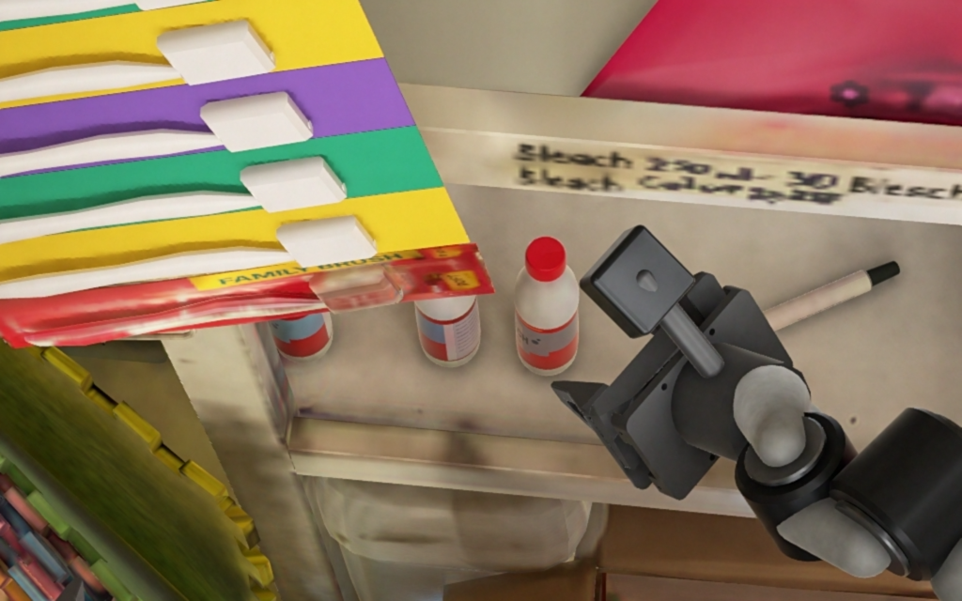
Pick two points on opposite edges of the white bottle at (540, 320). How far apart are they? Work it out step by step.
Physical size ≈ 4.0 cm
Edge pixels: (515, 320), (578, 320)
Size in the image = 578 - 515 = 63 px
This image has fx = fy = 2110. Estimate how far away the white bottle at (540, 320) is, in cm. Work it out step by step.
Depth = focal length × physical size / size in the image = 2110 × 4.0 / 63 = 134.0 cm
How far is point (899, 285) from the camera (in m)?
1.409
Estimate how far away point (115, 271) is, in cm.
91.6
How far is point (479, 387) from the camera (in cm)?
139.0
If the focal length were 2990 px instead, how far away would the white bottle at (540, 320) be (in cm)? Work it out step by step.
Depth = focal length × physical size / size in the image = 2990 × 4.0 / 63 = 189.8 cm
